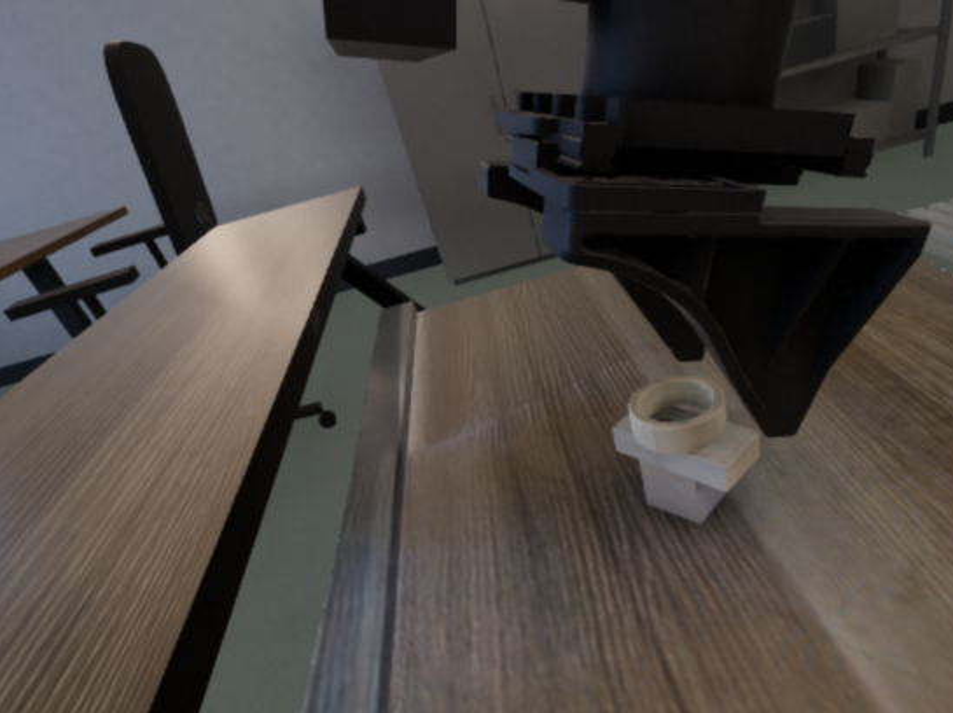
The physical width of the wooden ring comes out to 4.0 cm.
The camera sees the small wooden block located at column 681, row 495 at a depth of 27.7 cm.
The range from the camera to the flat wooden block located at column 716, row 472 is 24.7 cm.
